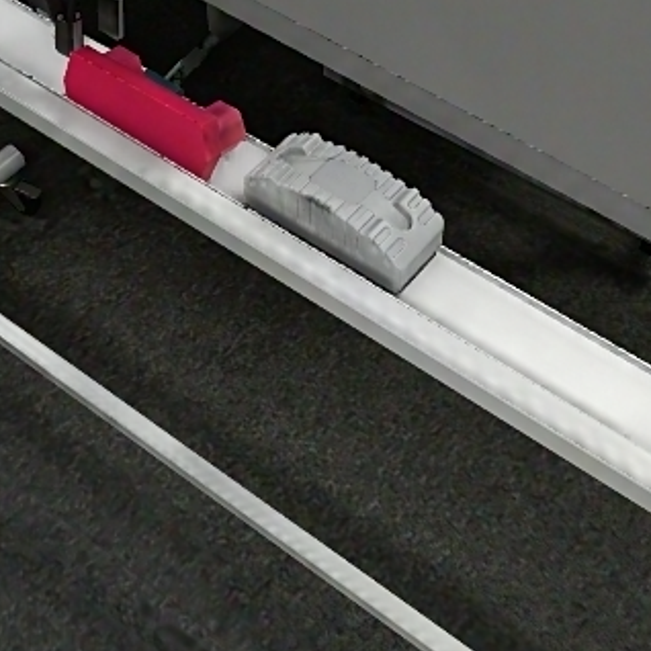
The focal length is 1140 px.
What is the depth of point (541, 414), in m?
0.72
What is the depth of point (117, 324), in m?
1.61
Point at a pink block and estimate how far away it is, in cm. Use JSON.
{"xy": [144, 99], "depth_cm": 84.1}
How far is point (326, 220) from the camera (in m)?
0.79
